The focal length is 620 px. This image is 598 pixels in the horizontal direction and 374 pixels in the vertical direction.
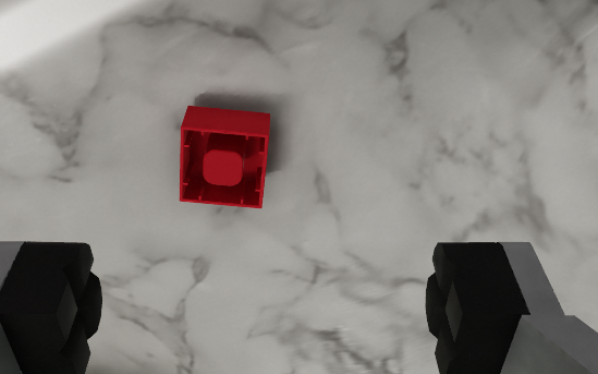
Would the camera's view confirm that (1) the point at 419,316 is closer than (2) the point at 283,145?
No

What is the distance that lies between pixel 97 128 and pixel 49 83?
2.4 centimetres

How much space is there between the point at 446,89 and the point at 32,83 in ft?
0.52

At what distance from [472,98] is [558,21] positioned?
0.04 meters

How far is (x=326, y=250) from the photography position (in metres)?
0.28

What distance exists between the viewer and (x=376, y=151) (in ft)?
0.83

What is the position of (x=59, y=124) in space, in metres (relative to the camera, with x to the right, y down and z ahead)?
(-0.095, -0.025, 0.244)

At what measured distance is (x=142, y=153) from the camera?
0.25m

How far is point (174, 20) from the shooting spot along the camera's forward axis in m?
0.22

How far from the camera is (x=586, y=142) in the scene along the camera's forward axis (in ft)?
0.83

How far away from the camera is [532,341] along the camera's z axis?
8.7cm

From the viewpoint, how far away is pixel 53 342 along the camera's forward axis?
0.09 meters

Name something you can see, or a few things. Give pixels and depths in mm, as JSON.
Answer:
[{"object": "red block", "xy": [220, 170], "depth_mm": 230}]

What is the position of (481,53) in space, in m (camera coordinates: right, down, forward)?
(0.068, -0.049, 0.233)

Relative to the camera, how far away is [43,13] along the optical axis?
0.22 meters

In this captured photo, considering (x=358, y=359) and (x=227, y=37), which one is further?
(x=358, y=359)

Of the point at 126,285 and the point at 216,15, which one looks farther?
the point at 126,285

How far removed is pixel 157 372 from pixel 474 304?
259 mm
